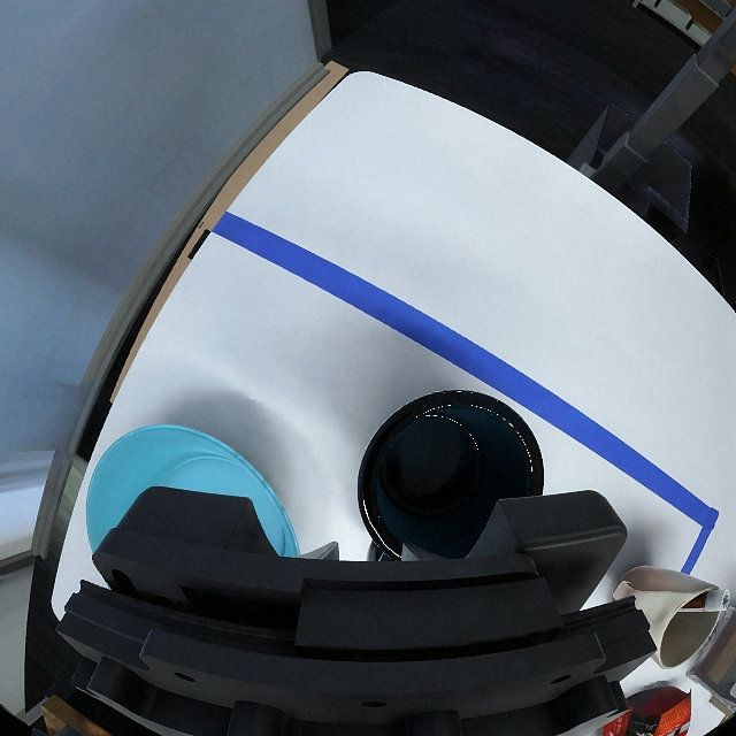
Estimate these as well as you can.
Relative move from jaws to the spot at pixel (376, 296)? Right: 0.1 inches, up: 3.0 inches, forward: 7.0 inches.
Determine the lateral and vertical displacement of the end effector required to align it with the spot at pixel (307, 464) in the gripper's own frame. Left: 1.9 inches, down: 1.6 inches.
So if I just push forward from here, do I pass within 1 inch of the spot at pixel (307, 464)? No.
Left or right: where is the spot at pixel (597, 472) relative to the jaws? Right.
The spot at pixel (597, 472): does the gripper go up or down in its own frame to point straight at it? Down.
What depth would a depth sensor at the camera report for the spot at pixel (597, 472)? 10.5 inches.
